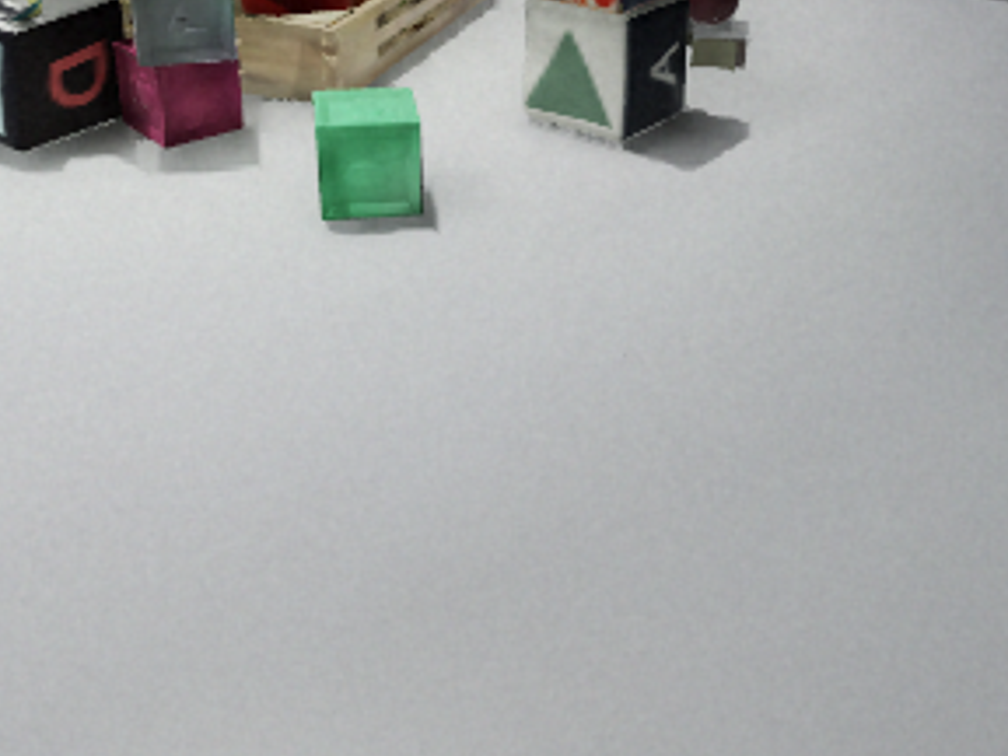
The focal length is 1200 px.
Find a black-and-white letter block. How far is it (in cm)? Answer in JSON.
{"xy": [33, 96], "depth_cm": 68.3}
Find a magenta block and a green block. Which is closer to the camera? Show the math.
Magenta block: pixel (204, 99), depth ≈ 71.7 cm
Green block: pixel (355, 155), depth ≈ 62.1 cm
Comparison: 62.1 < 71.7
Closer: green block
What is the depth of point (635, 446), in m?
0.47
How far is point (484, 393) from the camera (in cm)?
49.4
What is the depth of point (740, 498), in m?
0.44
